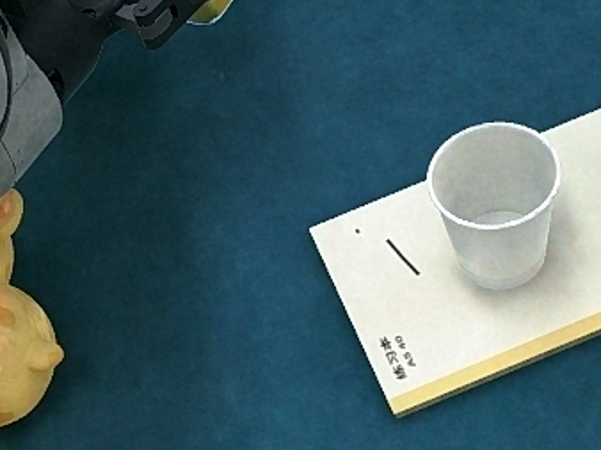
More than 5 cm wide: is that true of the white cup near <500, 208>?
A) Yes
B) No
A)

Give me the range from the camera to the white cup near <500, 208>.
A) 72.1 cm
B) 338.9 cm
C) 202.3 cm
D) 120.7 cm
A)

